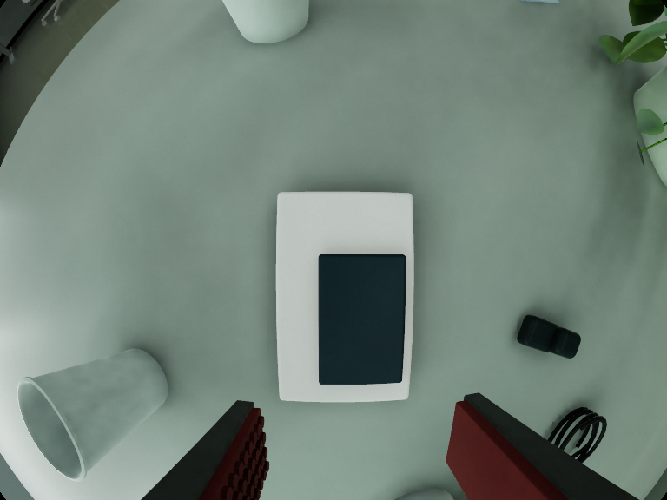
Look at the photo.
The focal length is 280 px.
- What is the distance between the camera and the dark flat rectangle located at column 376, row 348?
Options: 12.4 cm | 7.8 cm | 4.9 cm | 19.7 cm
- 12.4 cm
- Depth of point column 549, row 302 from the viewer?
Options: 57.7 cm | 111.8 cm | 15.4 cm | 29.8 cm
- 15.4 cm
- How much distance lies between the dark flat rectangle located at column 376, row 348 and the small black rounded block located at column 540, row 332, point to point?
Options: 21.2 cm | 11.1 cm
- 11.1 cm
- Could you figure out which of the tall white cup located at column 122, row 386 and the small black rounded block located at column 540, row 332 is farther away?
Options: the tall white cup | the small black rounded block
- the small black rounded block
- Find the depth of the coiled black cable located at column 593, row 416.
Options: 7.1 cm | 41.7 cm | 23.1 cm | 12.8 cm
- 12.8 cm
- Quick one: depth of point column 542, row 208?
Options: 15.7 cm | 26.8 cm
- 15.7 cm
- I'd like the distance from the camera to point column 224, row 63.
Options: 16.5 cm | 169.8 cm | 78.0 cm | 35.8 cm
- 16.5 cm
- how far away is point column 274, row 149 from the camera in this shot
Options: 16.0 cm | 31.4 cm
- 16.0 cm
